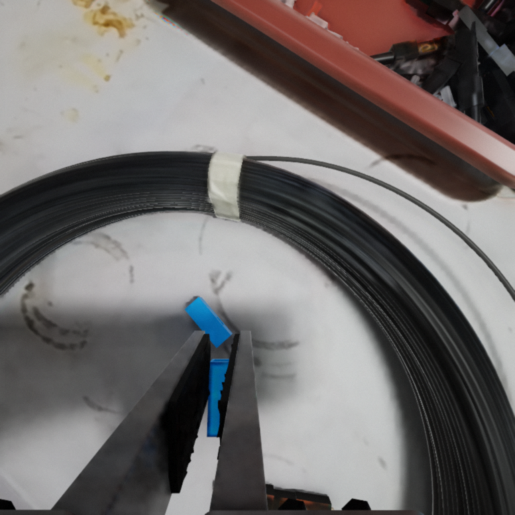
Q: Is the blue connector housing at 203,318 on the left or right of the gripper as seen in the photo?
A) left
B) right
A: A
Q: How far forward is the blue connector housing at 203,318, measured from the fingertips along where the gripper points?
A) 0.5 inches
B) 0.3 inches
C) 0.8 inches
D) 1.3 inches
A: D
